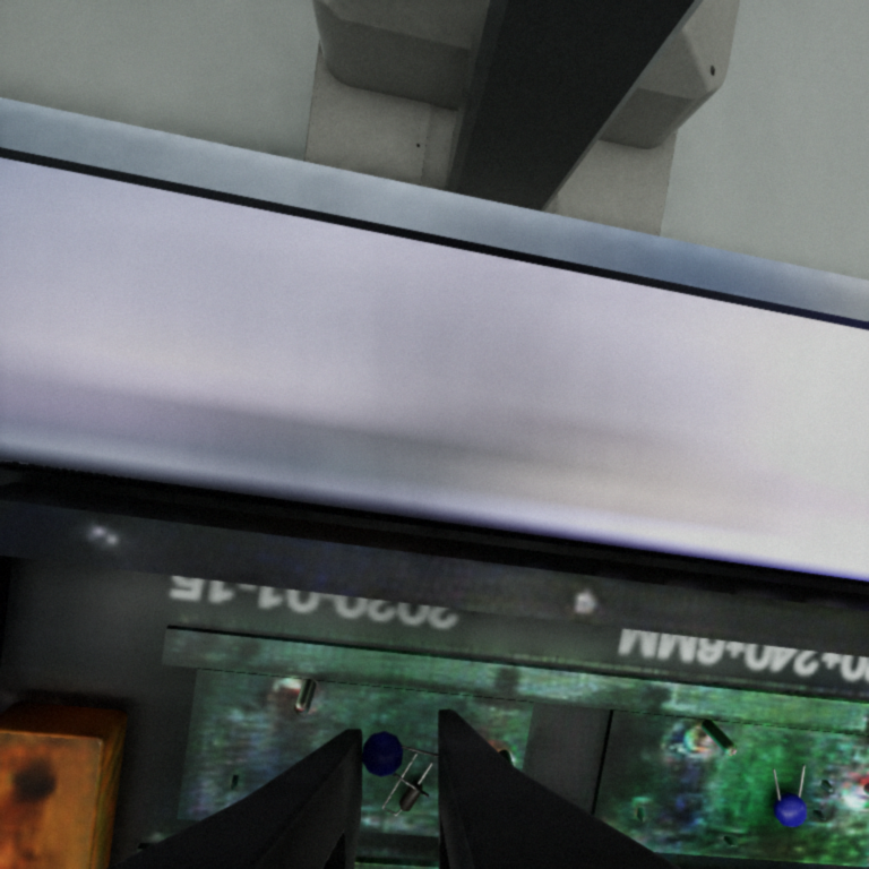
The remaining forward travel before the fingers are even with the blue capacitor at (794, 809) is 16 mm.
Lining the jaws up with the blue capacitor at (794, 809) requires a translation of 82 mm right and 23 mm down.
